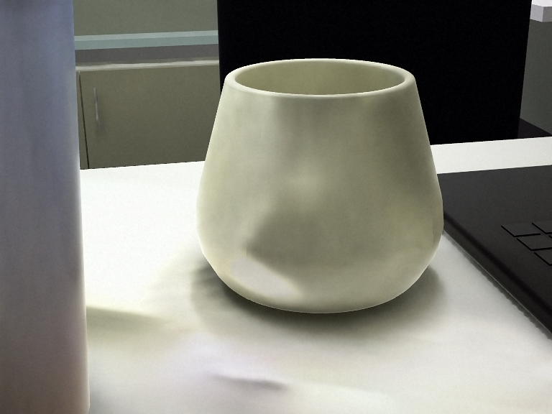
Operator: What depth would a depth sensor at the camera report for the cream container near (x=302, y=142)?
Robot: 330mm.
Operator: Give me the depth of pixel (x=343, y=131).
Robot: 330mm.
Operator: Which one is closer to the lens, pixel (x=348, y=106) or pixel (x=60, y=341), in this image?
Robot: Pixel (x=60, y=341).
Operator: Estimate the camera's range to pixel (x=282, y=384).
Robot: 308mm.
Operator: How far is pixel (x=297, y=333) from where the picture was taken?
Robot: 345mm.
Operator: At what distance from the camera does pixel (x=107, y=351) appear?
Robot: 333mm.
